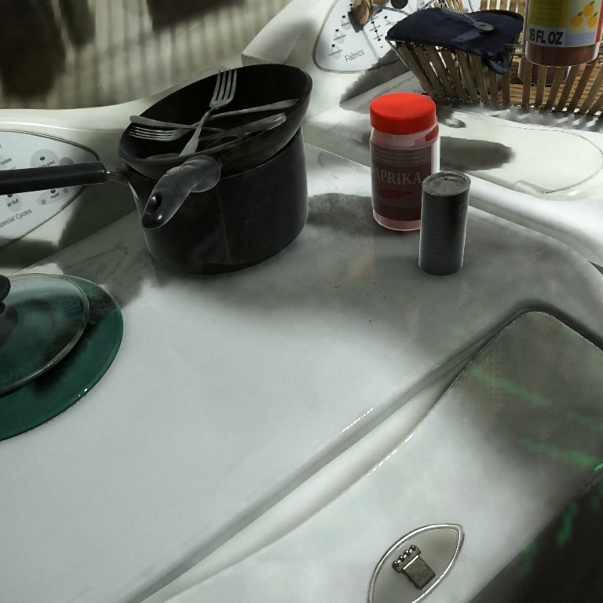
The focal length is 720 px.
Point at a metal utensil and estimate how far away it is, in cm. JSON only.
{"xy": [180, 133], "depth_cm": 75.2}
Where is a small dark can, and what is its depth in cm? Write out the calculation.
Location: (448, 227)
Edges: (442, 275), (446, 171)
Span in pixels = √((446 - 442)² + (275 - 171)²) = 104 px
Physical span ≈ 9.7 cm
Depth = focal length · physical span / span in pixels = 720 · 9.7 / 104 = 67.2 cm
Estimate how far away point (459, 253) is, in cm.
66.7
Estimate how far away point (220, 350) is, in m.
0.654
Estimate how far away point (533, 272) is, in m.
0.668
